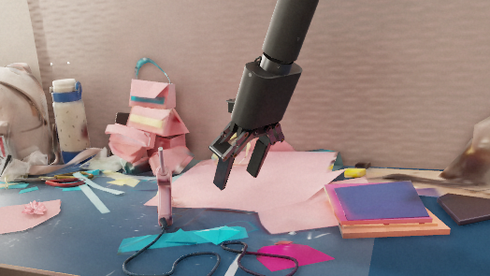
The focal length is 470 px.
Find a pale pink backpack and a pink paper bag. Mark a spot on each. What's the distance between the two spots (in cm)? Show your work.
Pale pink backpack: pixel (3, 106), depth: about 118.9 cm
Pink paper bag: pixel (153, 119), depth: about 111.1 cm
Offset across the image: about 39.2 cm
Depth offset = 118.9 - 111.1 = 7.8 cm
Total distance = sqrt(offset across the image^2 + depth offset^2) = sqrt(39.2^2 + 7.8^2) = 40.0 cm
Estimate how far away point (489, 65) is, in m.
0.90
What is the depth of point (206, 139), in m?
1.18
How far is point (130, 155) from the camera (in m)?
1.11
